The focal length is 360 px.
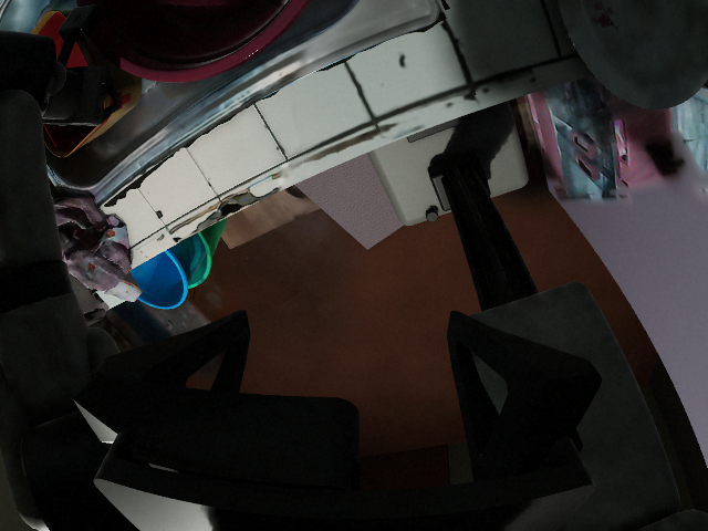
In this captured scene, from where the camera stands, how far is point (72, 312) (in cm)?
16.5

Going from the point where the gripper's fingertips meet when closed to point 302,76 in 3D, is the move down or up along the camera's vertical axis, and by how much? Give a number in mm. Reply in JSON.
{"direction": "up", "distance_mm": 220}

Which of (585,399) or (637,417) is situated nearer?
(585,399)

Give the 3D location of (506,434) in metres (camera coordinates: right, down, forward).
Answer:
(0.045, 0.050, 0.090)

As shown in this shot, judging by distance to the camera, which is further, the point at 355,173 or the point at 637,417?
the point at 355,173

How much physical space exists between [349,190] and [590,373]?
4.225ft

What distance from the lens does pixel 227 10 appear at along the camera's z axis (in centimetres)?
35.9

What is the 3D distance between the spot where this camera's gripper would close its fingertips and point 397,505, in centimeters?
10.5

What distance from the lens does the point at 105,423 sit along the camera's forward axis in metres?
0.062

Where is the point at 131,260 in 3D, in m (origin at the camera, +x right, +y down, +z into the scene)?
(-0.352, -0.008, 0.486)

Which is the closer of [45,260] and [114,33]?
[45,260]

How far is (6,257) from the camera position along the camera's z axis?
0.431 ft

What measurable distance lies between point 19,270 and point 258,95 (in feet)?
0.945

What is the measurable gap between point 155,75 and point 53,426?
0.368 meters

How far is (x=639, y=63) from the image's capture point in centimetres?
26.2

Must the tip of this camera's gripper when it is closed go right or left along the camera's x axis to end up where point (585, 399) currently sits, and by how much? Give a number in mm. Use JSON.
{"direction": "right", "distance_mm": 65}

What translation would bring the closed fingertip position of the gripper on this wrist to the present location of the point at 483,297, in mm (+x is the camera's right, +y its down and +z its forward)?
(214, 26, 396)

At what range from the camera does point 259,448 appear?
0.060 meters

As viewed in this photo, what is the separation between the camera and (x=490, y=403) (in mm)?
123

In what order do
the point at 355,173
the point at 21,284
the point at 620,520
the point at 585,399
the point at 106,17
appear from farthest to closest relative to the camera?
the point at 355,173 > the point at 106,17 > the point at 620,520 > the point at 21,284 > the point at 585,399

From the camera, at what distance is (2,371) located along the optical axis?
0.131m

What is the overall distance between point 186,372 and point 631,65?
0.471m

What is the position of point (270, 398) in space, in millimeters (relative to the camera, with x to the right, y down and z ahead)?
(-18, 28, 71)

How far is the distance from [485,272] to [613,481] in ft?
1.500

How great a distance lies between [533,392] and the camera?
0.255 ft

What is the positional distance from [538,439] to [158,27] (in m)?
0.550

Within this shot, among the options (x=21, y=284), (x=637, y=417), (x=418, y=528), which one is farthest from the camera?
(x=637, y=417)
